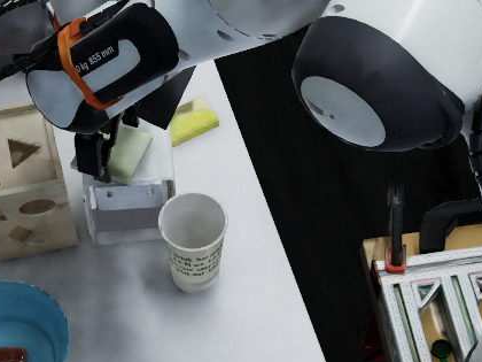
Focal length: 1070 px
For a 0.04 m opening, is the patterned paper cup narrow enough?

no

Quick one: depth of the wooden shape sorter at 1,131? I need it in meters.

approx. 1.38 m

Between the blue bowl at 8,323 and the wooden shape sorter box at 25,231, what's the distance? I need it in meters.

approx. 0.14 m

